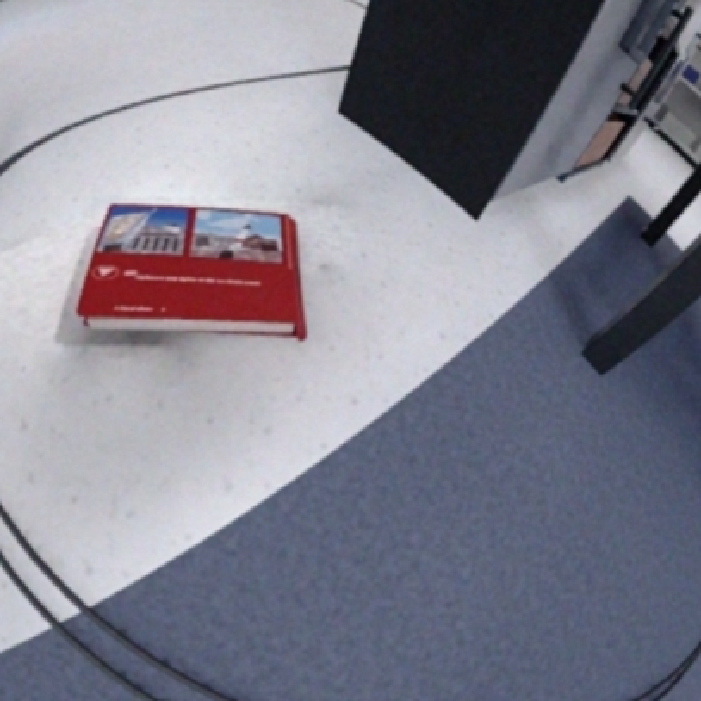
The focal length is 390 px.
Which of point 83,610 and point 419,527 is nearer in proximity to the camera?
point 83,610

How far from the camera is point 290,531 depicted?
21.2 centimetres

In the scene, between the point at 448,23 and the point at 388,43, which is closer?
the point at 448,23

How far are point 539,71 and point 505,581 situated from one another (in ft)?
1.421

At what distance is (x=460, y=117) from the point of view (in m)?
0.369

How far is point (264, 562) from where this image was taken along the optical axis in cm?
19.8

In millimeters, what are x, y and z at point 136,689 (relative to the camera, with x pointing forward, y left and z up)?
(132, 112, -186)

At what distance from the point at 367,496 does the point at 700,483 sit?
0.430 m

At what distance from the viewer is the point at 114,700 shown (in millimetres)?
126

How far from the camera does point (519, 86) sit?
11.86 inches

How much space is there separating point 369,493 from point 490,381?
14.2 centimetres

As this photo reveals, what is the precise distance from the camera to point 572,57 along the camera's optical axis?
24.5 cm

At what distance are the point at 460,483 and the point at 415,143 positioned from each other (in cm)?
38.9

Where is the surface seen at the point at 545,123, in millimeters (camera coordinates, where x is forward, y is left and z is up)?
(326, -207, 234)

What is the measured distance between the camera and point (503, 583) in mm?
224

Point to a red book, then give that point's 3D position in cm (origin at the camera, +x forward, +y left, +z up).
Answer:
(200, 293), at (25.2, 10.3, 3.8)

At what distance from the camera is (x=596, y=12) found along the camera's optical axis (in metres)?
0.201

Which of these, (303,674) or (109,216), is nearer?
(303,674)

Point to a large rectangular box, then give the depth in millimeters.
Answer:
(596, 80), 320 millimeters
